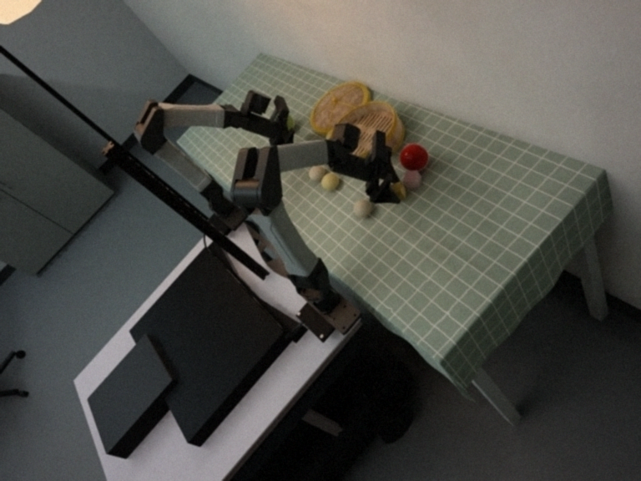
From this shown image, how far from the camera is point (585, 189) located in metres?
1.053

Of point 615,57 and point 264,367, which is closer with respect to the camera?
point 615,57

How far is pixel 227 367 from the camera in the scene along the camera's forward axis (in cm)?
128.0

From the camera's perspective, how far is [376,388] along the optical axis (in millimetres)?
1664

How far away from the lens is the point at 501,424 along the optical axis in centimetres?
159.1

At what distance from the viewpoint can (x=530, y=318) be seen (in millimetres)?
1722

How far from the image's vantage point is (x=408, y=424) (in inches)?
67.68

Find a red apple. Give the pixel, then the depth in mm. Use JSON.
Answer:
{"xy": [410, 157], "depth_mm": 1272}

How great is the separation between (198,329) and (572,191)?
1035mm

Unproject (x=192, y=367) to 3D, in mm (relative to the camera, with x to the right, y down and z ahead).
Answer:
(-353, 349, 1345)

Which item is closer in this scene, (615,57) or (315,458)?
(615,57)

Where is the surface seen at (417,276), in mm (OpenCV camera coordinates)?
(230, 86, 1152)

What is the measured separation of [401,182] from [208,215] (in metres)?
1.958

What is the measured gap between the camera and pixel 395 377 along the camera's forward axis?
1.652m

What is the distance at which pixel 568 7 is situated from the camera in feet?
2.574

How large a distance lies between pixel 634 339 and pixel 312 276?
3.627 ft

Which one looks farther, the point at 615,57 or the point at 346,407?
the point at 346,407

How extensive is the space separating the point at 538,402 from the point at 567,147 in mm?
886
